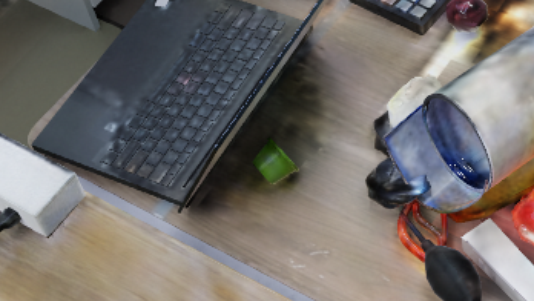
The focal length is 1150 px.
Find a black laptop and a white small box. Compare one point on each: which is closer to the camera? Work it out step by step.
Black laptop: at (143, 103), depth ≈ 143.6 cm
White small box: at (502, 251), depth ≈ 126.8 cm
Compare the depths: 126.8 < 143.6
Answer: white small box
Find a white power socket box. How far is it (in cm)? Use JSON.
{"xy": [40, 181], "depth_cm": 128.9}
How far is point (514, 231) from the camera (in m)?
1.316
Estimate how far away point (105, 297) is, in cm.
126.5
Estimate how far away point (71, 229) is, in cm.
131.2
